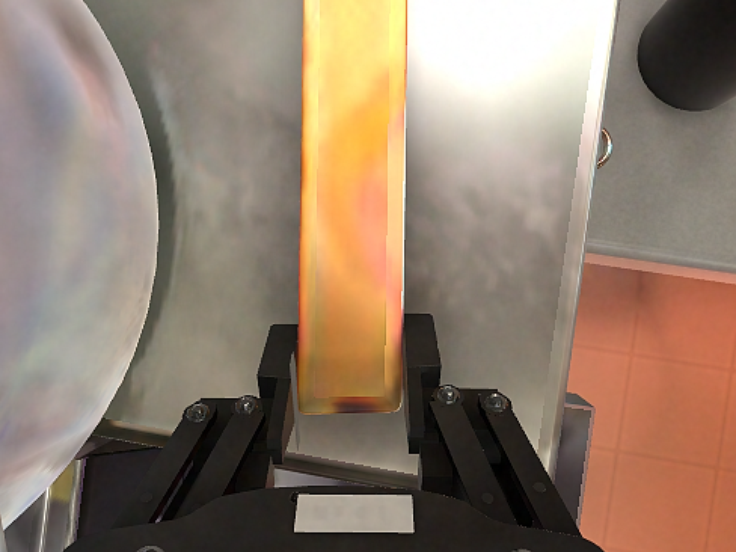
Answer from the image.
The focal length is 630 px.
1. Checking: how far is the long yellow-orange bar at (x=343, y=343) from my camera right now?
6.1 in
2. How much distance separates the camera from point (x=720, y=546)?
37.5 in
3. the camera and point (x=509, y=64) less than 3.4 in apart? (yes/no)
no
